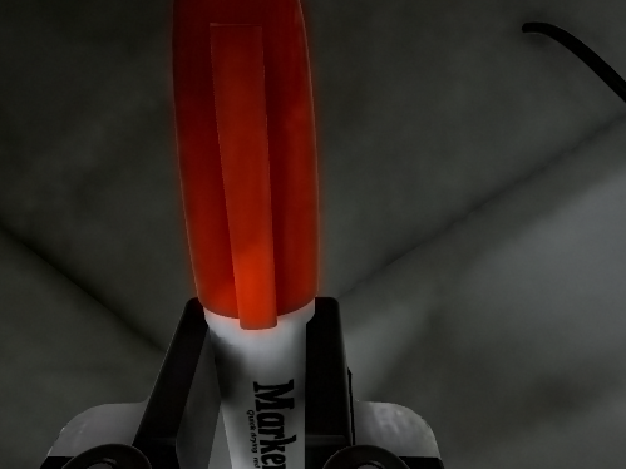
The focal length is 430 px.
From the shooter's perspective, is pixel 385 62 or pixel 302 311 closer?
pixel 302 311

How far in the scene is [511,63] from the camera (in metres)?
0.173

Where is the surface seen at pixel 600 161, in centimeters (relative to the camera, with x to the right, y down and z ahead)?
(11.1, -2.7, 17.2)

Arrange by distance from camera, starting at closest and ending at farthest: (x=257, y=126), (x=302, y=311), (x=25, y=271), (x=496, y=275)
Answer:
(x=257, y=126), (x=302, y=311), (x=496, y=275), (x=25, y=271)

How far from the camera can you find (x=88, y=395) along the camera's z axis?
179 millimetres

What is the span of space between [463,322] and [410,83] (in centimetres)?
9.5

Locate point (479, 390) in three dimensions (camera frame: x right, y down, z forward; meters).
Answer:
(0.051, 0.048, 0.128)

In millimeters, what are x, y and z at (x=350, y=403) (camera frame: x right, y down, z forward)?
(6, 27, 66)

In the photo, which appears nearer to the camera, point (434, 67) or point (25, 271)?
point (434, 67)

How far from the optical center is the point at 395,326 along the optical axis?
17.4 centimetres

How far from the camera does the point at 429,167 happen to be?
0.625 ft

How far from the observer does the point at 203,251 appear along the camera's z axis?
2.70 inches

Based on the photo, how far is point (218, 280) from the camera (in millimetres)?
70

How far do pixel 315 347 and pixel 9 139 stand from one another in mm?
176

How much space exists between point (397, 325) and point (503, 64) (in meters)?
0.110

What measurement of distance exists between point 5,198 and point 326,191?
14.4 centimetres

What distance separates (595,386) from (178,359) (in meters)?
0.104

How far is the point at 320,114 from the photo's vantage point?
17.9 cm

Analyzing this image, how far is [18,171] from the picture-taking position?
7.31 inches

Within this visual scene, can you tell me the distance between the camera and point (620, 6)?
16.6cm

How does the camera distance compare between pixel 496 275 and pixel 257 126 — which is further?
pixel 496 275

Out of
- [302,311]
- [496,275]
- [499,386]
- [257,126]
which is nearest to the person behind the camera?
[257,126]
